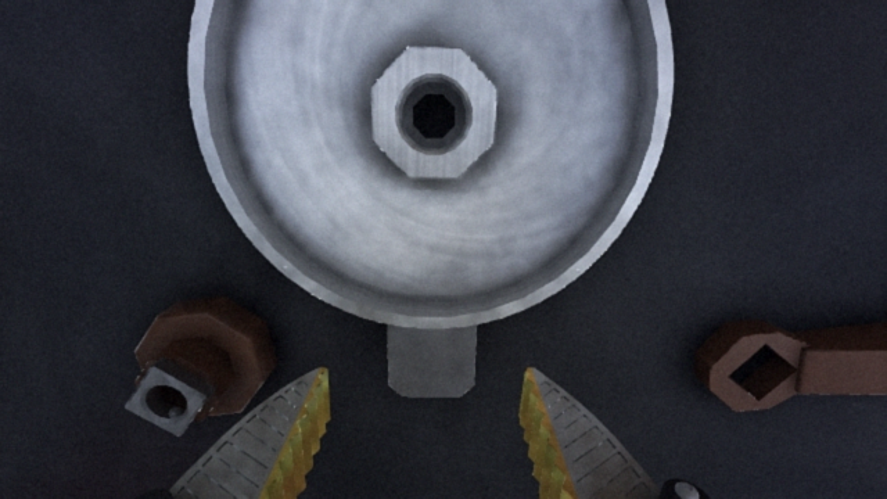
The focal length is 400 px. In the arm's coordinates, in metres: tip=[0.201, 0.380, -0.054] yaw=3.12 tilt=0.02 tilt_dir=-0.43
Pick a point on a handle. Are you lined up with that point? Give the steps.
Handle: pixel (836, 363)
Going straight down, the gripper lands at: (425, 360)
Gap right in the picture ~ 0.139 m
Gap up in the picture ~ -0.009 m
Picture right, in the arm's axes = (cos(yaw), sin(yaw)) = (cos(3.12), sin(3.12)) = (-1.000, 0.022)
Picture up, in the arm's axes = (-sin(yaw), cos(yaw)) = (-0.022, -1.000)
Move = gap right * picture right + gap up * picture up = 0.139 * (-1.000, 0.022) + (-0.009) * (-0.022, -1.000) = (-0.139, 0.012) m
Target = tip + move = (0.201, 0.380) + (-0.139, 0.012) = (0.062, 0.392) m
Length of the move = sqrt((-0.139)**2 + 0.012**2) = 0.140 m
Lined up (within 0.02 m)? 0.140 >= 0.02, so no
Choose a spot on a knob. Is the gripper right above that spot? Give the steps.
Knob: pixel (221, 363)
Going straight down, the gripper lands at: (425, 360)
Gap right in the picture ~ -0.066 m
Gap up in the picture ~ -0.006 m
Picture right, in the arm's axes = (cos(yaw), sin(yaw)) = (cos(3.12), sin(3.12)) = (-1.000, 0.022)
Picture up, in the arm's axes = (-sin(yaw), cos(yaw)) = (-0.022, -1.000)
Move = gap right * picture right + gap up * picture up = -0.066 * (-1.000, 0.022) + (-0.006) * (-0.022, -1.000) = (0.066, 0.005) m
Target = tip + move = (0.201, 0.380) + (0.066, 0.005) = (0.267, 0.385) m
Length of the move = sqrt(0.066**2 + 0.005**2) = 0.066 m
Lined up (within 0.02 m)? 0.066 >= 0.02, so no
